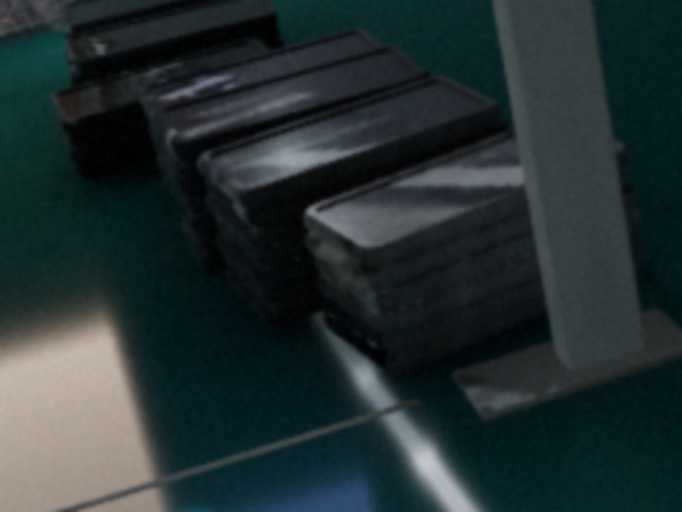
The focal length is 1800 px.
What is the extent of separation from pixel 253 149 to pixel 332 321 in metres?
0.103

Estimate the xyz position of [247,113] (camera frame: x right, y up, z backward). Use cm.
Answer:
(-4.7, 7.2, -91.0)

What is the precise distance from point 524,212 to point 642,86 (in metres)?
0.286

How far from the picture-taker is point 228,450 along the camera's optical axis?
0.739 metres

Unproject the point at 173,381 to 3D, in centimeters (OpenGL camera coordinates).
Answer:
(-7.4, -5.6, -80.6)

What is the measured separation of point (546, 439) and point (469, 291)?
9.4cm

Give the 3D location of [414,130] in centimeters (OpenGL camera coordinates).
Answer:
(3.4, 5.8, -83.2)

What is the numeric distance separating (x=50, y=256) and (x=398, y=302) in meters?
0.288

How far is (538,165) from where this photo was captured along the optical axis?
69.5 cm

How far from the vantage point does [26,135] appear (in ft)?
3.867

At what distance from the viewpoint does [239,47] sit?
112.6 cm

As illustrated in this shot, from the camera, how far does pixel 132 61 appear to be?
3.727ft

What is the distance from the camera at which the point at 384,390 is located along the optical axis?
0.758 m

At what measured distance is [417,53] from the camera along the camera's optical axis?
117.0 centimetres

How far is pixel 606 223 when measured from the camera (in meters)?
0.711

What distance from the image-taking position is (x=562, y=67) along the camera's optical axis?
0.683 m
